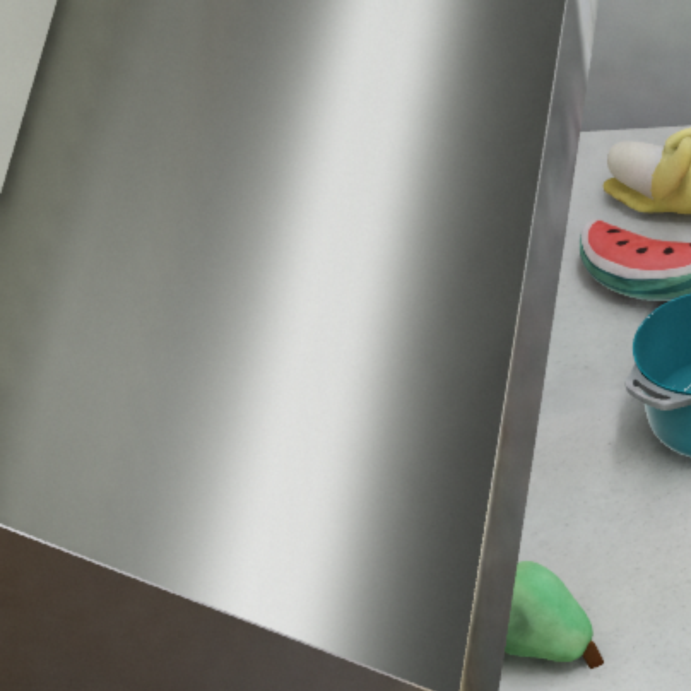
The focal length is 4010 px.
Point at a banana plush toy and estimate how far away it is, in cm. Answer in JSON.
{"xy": [637, 188], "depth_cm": 321.5}
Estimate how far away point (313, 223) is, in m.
2.181
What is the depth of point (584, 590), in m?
2.938
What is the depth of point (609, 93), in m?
3.386
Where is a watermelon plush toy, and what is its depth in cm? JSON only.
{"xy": [683, 269], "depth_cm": 311.6}
